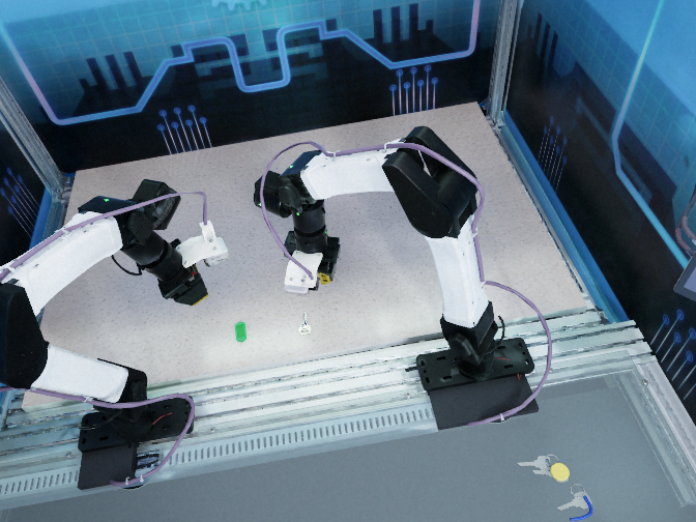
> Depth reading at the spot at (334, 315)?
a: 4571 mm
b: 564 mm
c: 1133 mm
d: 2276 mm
c: 1133 mm
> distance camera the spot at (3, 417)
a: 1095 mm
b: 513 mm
a: 1095 mm
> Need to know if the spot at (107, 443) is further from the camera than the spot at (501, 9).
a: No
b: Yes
a: No
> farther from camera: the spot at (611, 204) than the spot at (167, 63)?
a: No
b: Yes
a: No
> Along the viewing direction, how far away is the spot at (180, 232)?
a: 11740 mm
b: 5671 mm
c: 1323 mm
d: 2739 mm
c: 1323 mm
